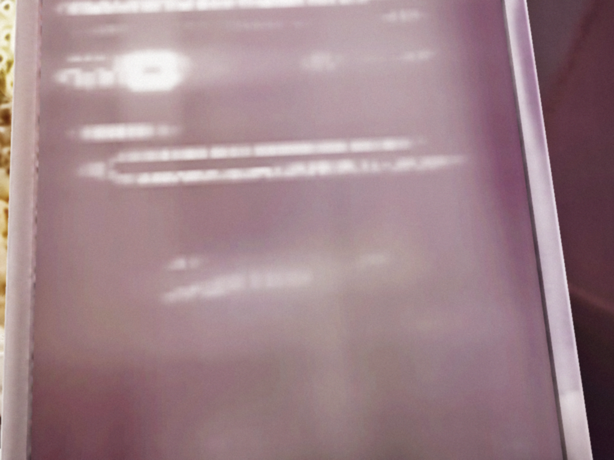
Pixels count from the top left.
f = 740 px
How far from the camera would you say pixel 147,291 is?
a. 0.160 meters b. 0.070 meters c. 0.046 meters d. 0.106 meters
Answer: d. 0.106 meters
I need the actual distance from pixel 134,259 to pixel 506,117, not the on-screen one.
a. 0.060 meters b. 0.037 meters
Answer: a. 0.060 meters
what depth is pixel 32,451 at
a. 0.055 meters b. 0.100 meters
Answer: b. 0.100 meters
